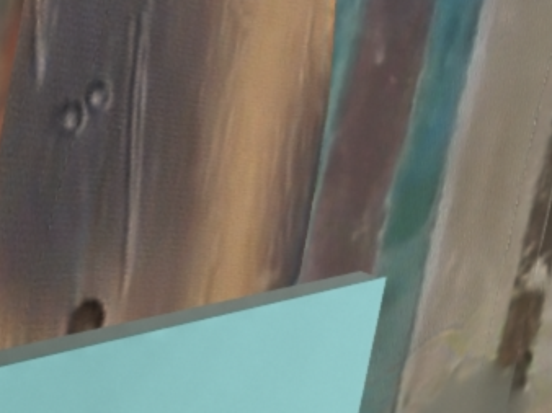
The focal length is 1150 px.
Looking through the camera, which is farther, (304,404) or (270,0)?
(270,0)

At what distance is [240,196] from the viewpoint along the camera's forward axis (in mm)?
702

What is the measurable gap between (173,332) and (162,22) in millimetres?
450

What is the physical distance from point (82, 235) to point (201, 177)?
9.2cm

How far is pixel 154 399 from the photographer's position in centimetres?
17.5

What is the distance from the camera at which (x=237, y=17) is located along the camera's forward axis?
652 mm

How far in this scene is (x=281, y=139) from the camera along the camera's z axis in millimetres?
718

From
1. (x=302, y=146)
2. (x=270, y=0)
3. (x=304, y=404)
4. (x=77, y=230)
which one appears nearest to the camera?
(x=304, y=404)

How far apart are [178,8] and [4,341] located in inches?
7.78

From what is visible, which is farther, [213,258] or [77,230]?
[213,258]

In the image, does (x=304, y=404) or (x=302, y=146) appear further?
(x=302, y=146)

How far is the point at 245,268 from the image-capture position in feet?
2.384

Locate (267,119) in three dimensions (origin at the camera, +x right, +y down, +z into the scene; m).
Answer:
(-0.005, -0.053, 0.701)

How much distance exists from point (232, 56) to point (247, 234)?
4.71 inches

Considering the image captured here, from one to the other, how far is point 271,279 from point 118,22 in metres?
0.236

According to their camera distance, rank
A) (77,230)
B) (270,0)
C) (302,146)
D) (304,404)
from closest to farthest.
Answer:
1. (304,404)
2. (77,230)
3. (270,0)
4. (302,146)

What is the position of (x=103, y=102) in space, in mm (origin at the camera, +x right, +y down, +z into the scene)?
(-89, -54, 589)

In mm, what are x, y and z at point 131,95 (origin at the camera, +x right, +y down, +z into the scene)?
(-76, -59, 603)

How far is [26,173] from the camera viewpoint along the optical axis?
0.562m

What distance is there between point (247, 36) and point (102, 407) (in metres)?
0.515

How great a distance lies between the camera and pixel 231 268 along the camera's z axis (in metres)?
0.715

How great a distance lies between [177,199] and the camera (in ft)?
2.154

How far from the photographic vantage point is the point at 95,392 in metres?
0.163
